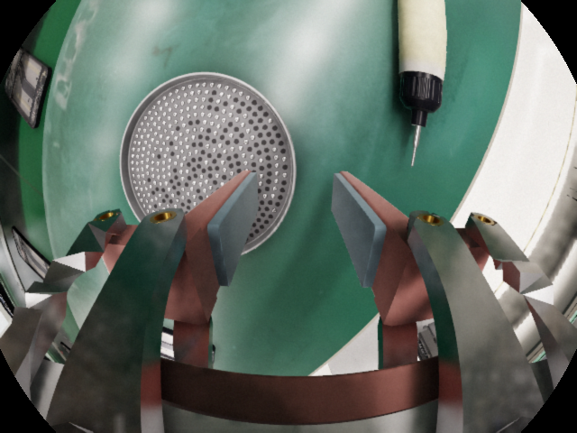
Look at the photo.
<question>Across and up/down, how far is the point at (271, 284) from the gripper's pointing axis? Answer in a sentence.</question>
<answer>The in-plane displacement from the gripper axis to the point at (271, 284) amounts to 0.7 inches to the left and 3.4 inches down.</answer>
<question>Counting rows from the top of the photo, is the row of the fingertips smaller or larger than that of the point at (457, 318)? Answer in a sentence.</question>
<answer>The row number is smaller for the fingertips.</answer>
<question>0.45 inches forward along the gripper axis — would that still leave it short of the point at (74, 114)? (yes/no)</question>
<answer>yes</answer>
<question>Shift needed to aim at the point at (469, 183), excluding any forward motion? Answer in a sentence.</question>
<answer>Move the gripper 5.6 inches to the right and 0.1 inches up.</answer>
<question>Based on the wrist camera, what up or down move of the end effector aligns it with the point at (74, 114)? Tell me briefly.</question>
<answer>2.7 inches up in the tool frame.</answer>
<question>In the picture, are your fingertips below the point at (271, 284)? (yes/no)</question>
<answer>No.</answer>
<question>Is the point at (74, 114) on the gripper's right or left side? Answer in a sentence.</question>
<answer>It's left for the point at (74, 114).</answer>
